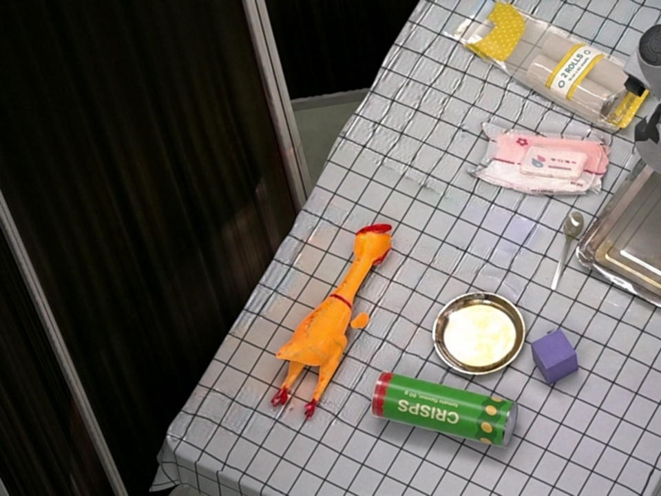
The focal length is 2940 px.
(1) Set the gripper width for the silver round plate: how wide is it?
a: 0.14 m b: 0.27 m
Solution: a
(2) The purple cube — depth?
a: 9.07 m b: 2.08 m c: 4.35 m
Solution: c
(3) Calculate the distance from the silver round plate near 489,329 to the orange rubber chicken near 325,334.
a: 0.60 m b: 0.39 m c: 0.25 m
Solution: c
